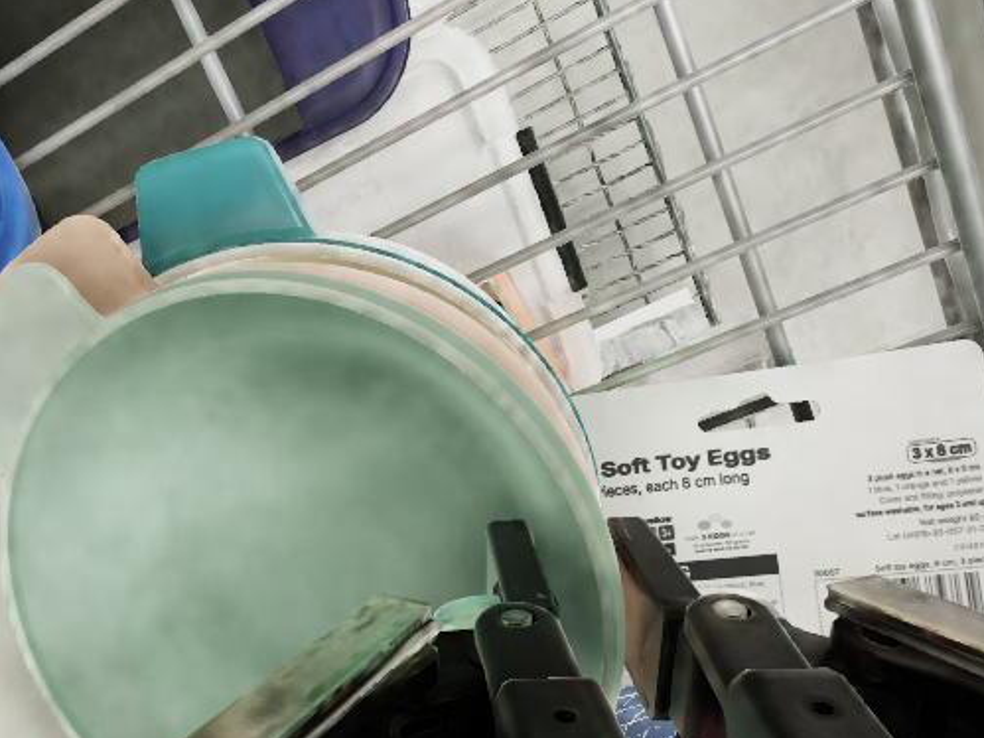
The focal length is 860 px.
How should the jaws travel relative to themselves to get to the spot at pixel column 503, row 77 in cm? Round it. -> Left: 1 centimetre; up: 9 centimetres; forward: 7 centimetres.
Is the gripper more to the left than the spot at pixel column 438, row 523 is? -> Nope.
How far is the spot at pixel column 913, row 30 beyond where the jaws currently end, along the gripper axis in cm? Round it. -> 6 centimetres.
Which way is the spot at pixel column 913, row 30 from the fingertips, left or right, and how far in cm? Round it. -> Right: 8 centimetres.
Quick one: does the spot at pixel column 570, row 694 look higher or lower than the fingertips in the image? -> In the image, the spot at pixel column 570, row 694 appears lower than the fingertips.
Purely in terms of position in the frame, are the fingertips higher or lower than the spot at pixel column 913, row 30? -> The fingertips are lower in the frame.
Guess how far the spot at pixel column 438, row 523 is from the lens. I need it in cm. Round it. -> 18 centimetres.
